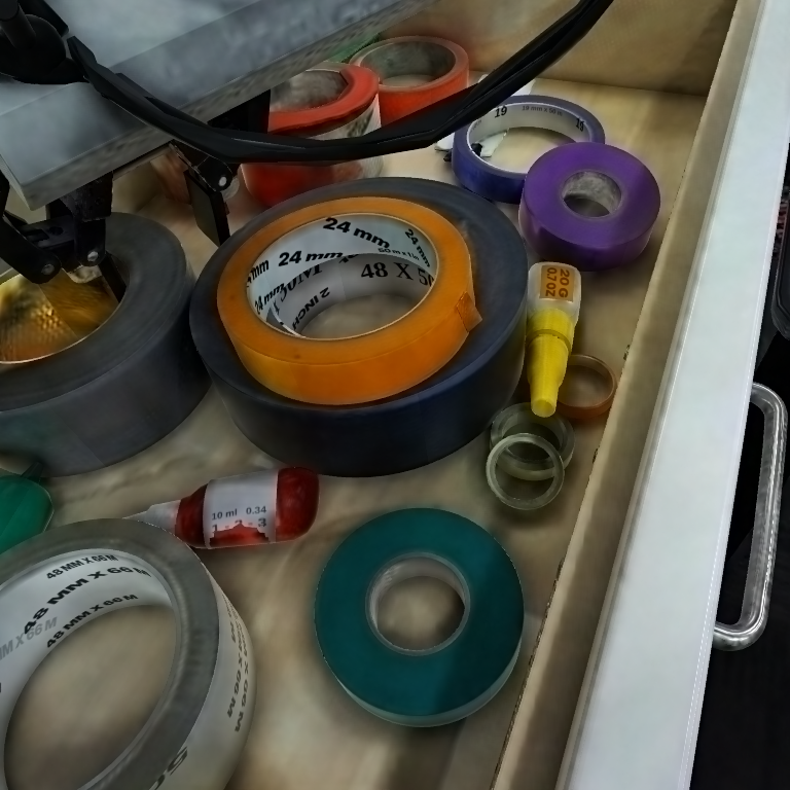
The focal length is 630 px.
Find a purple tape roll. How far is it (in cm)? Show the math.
Pixel: (576, 243)
Opposite edges: (523, 186), (653, 226)
Apparent span = √((653 - 523)² + (226 - 186)²) = 136 px
Physical span ≈ 7.0 cm
Distance from the camera = focal length · physical span / apparent span = 630 · 7.0 / 136 = 32.4 cm
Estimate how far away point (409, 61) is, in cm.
48.7
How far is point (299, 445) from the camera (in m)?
0.258
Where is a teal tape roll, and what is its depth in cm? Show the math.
Pixel: (447, 682)
Opposite edges: (419, 508), (419, 727)
Apparent span = 727 - 508 = 219 px
Physical span ≈ 7.2 cm
Distance from the camera = focal length · physical span / apparent span = 630 · 7.2 / 219 = 20.7 cm
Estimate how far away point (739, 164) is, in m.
0.216
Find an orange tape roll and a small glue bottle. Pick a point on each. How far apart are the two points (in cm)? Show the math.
Orange tape roll: at (400, 349), depth ≈ 22.1 cm
Small glue bottle: at (224, 506), depth ≈ 23.6 cm
Difference across the image ≈ 8.8 cm
Depth difference = 23.6 - 22.1 = 1.5 cm
Total distance = √(difference across the image² + depth difference²) = √(8.8² + 1.5²) = 8.9 cm
